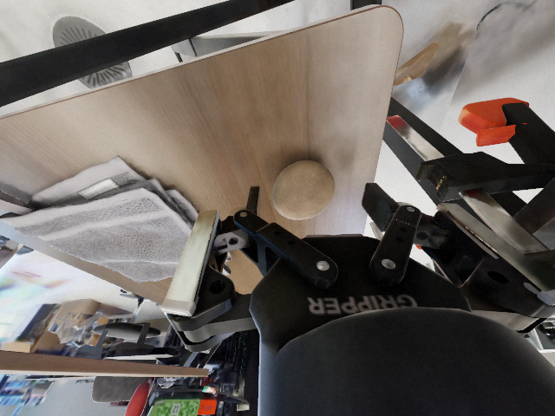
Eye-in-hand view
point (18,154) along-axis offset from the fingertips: 0.5 in
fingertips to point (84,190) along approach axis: 0.6 in
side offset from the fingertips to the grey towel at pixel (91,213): 8.2 in left
